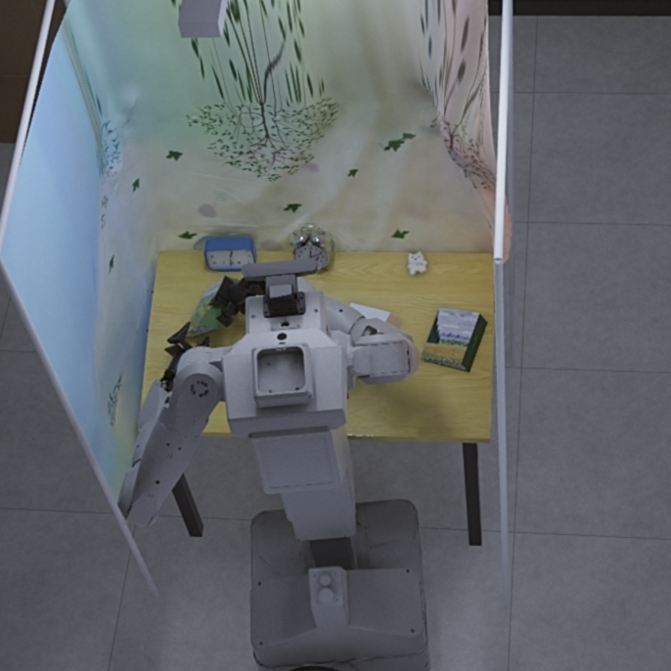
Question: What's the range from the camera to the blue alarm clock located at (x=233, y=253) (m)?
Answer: 4.61 m.

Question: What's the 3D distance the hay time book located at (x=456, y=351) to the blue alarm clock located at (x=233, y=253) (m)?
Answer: 0.72 m.

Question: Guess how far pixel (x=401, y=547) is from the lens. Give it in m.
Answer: 4.67 m.

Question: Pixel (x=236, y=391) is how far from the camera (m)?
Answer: 3.53 m.

